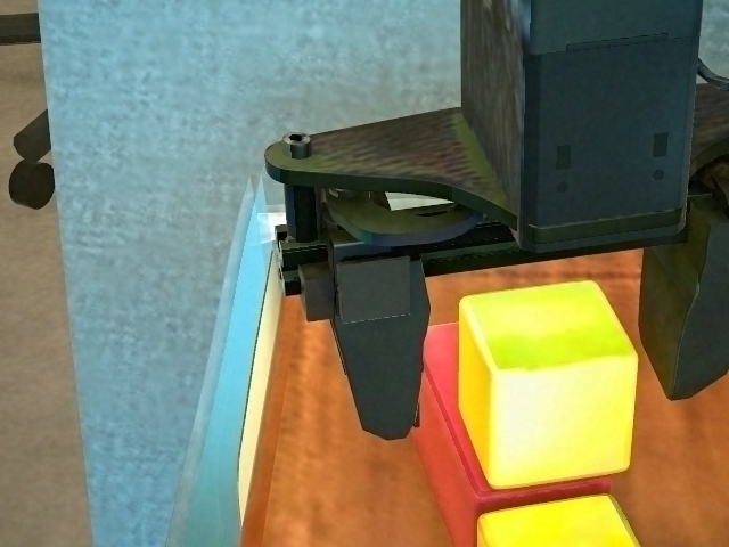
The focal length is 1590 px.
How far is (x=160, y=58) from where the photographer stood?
608 millimetres

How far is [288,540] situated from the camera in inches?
13.80

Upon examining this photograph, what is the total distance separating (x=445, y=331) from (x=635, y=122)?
123mm

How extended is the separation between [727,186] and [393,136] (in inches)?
2.48

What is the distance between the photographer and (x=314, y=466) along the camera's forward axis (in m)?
0.372

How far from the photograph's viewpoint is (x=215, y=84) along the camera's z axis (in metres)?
0.610

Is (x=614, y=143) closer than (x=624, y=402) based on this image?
Yes

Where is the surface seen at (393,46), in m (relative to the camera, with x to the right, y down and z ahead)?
(0.011, -0.086, 0.598)

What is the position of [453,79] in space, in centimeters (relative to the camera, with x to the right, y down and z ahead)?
(3.4, -7.3, 60.0)

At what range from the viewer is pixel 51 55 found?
1.999 feet

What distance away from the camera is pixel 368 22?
23.48 inches

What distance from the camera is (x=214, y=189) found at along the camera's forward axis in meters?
0.626

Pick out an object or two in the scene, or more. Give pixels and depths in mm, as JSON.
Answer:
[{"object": "yellow cube", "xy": [538, 366], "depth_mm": 303}]

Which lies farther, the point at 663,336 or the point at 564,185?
the point at 663,336

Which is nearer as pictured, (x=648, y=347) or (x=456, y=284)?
(x=648, y=347)

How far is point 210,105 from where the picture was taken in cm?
61.3

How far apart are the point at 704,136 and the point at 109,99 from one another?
1.216 ft

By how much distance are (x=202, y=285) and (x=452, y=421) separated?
318 millimetres
